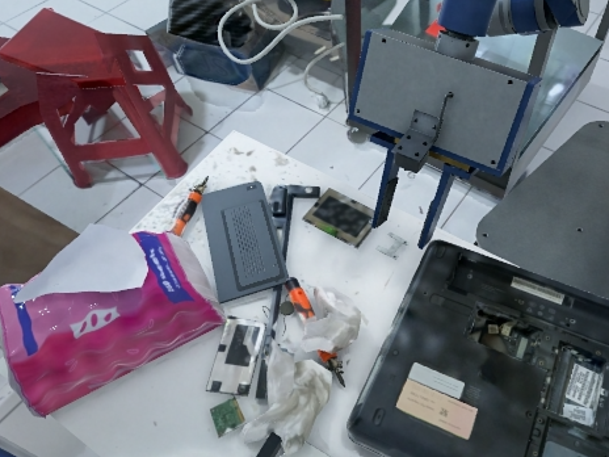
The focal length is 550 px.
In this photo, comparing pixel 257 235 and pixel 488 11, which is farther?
pixel 257 235

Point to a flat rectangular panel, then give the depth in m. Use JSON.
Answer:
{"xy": [339, 206], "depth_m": 0.661}

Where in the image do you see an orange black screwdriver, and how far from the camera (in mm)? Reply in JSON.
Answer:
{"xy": [188, 214], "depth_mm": 665}

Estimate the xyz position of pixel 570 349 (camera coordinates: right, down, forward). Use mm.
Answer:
(252, 115, 498)

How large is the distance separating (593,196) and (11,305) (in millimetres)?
1126

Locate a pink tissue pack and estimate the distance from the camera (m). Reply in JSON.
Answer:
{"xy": [124, 293], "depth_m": 0.517}

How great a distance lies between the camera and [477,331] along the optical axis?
525mm

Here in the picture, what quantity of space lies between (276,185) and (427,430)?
0.34m

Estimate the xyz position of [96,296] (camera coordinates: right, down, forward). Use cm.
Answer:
(-18.3, 5.9, 51.8)

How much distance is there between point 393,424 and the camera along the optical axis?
1.550ft

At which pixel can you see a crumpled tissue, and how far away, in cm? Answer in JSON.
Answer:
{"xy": [347, 318], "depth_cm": 53.2}

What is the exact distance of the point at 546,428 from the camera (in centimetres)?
45.6

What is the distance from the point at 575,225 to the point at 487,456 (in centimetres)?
83.3

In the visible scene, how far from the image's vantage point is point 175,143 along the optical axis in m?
1.88

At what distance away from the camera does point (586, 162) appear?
4.044ft

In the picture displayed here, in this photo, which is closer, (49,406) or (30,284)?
(30,284)

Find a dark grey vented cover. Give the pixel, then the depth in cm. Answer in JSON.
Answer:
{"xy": [251, 260], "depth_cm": 61.8}

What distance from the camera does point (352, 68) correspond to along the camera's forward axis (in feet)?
5.30

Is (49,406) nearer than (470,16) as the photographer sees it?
No

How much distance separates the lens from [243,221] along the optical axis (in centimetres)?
65.2

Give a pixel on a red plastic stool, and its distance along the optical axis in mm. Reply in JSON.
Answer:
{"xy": [99, 61], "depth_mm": 1673}

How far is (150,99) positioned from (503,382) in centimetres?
157.9

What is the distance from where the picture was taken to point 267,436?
1.664 feet
